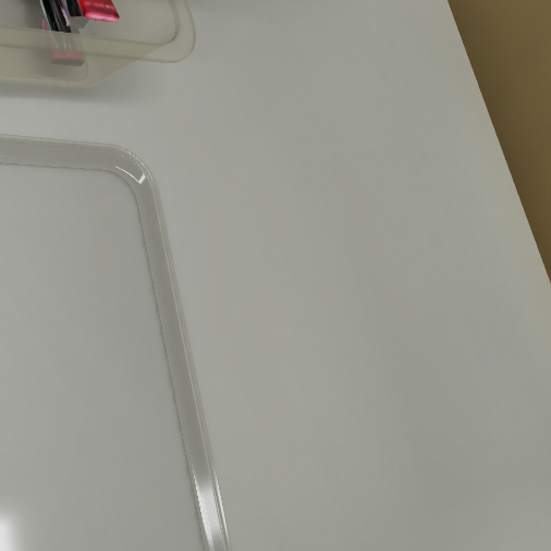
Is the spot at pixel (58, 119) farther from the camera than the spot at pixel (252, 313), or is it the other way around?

Depth comparison of the spot at pixel (58, 119) and the spot at pixel (252, 313): the farther is the spot at pixel (252, 313).

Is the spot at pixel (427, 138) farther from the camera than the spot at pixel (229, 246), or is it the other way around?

Depth comparison of the spot at pixel (427, 138) and the spot at pixel (229, 246): the farther is the spot at pixel (427, 138).

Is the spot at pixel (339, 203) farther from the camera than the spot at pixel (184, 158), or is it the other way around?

Depth comparison of the spot at pixel (339, 203) and the spot at pixel (184, 158): the farther is the spot at pixel (339, 203).

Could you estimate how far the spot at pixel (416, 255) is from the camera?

The photo places the spot at pixel (416, 255) at a depth of 503 mm.

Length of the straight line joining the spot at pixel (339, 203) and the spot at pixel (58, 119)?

A string stretched from the spot at pixel (339, 203) to the spot at pixel (58, 119) would measure 195 mm.

